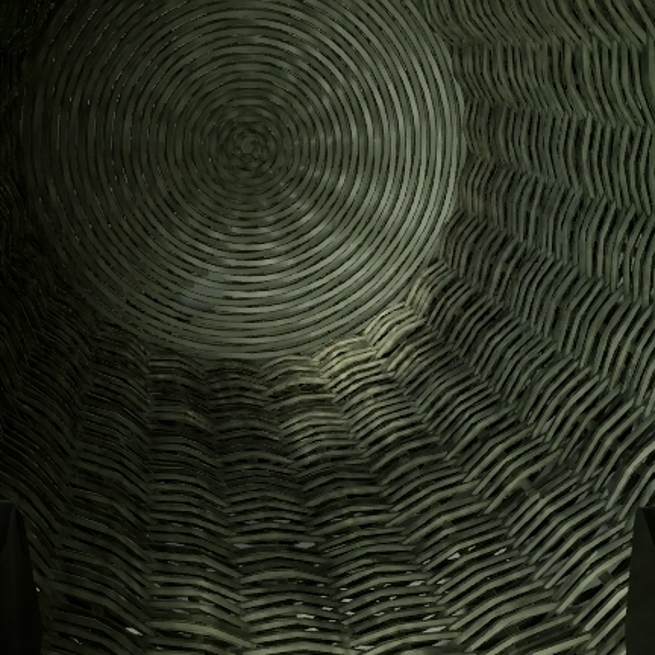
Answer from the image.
[request] What's the along-axis gap between the gripper tips and the spot at (642, 55), in meters?
[reply] 0.238
[request] The spot at (472, 209): still ahead of the fingertips after they advance 0.83 metres in the direction they face?
[reply] no
[request] Give the vertical distance between the gripper's pointing direction and the spot at (642, 55) in the hand-mounted camera view. In meters, please.
[reply] up 0.023
[request] Find the left/right offset of the spot at (472, 209) relative to the tips of the gripper. In meters, please.
[reply] right 0.035
[request] What about the spot at (519, 243), within 0.5 metres of the jaw tips?
[reply] yes
[request] To get my fingers lined up with the spot at (642, 55), which way and how far do I move sideways, in meters?
[reply] right 0.081
